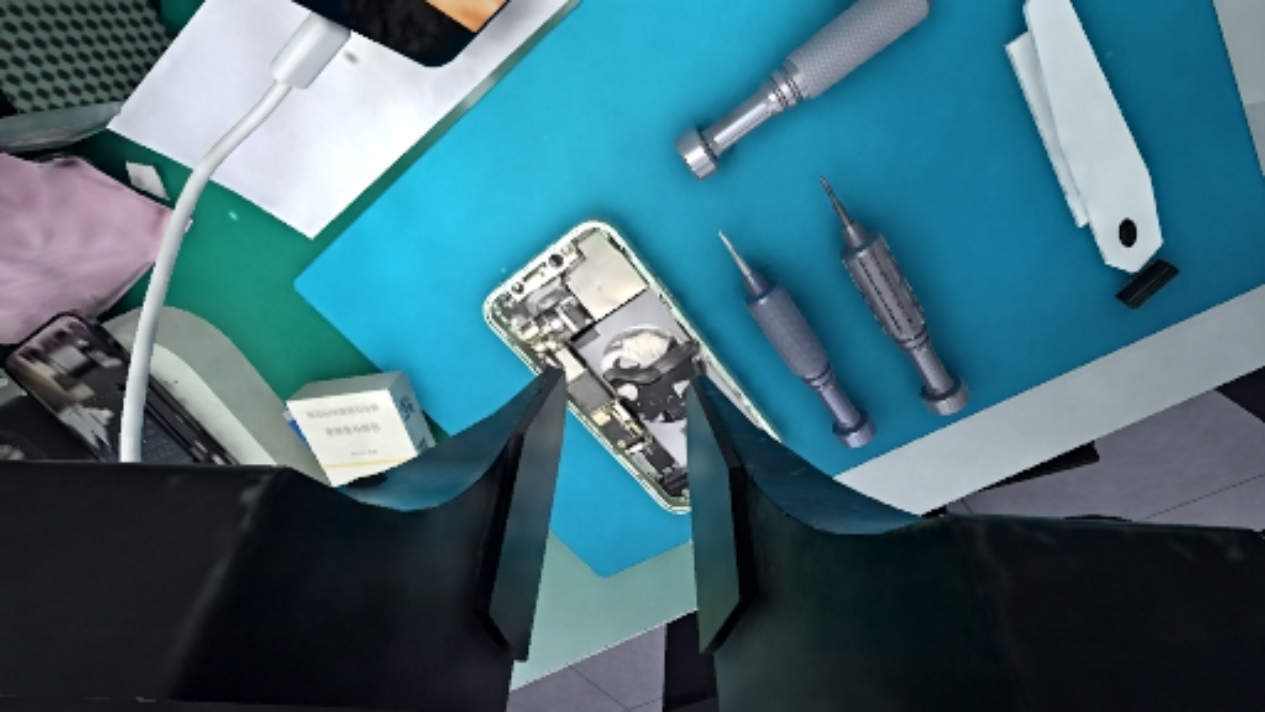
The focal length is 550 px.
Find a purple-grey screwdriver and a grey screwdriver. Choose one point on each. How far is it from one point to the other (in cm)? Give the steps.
Purple-grey screwdriver: at (806, 354), depth ≈ 21.9 cm
Grey screwdriver: at (898, 16), depth ≈ 16.2 cm
Difference across the image ≈ 10.0 cm
Depth difference = 21.9 - 16.2 = 5.7 cm
Total distance = √(difference across the image² + depth difference²) = √(10.0² + 5.7²) = 11.5 cm
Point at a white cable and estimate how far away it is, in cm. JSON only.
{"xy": [154, 297], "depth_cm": 14.1}
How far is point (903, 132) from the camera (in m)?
0.191
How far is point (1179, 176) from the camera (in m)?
0.190
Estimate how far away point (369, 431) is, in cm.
26.1
